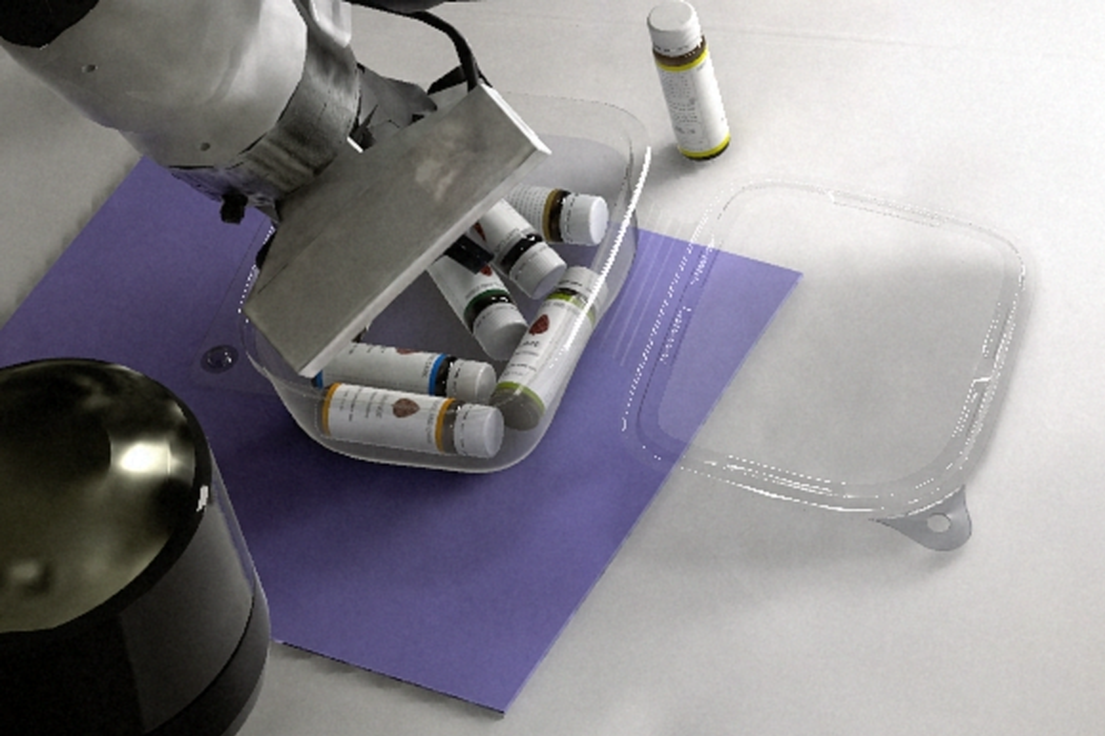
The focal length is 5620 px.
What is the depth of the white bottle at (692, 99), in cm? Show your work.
Real span ≈ 2.4 cm
Edge pixels: (666, 107), (719, 92)
Apparent span = √((719 − 666)² + (107 − 92)²) = 55 px
Distance from the camera = focal length × real span / apparent span = 5620 × 2.4 / 55 = 245.2 cm
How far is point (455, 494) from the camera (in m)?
2.352
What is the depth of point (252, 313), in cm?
221.6
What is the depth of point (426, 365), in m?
2.369
